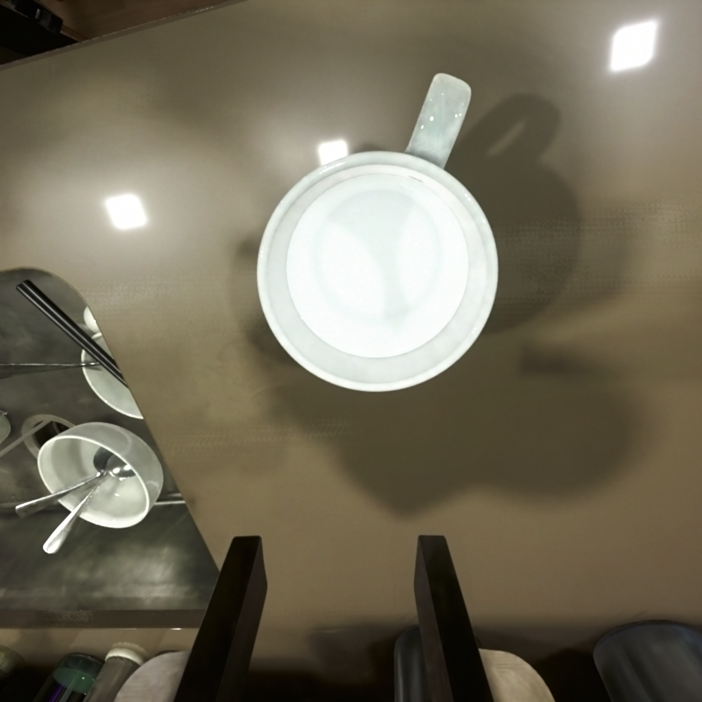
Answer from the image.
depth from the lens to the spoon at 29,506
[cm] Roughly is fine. 49 cm
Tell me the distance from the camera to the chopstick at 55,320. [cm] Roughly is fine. 35 cm
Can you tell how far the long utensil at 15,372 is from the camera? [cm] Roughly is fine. 34 cm
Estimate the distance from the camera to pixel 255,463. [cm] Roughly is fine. 27 cm
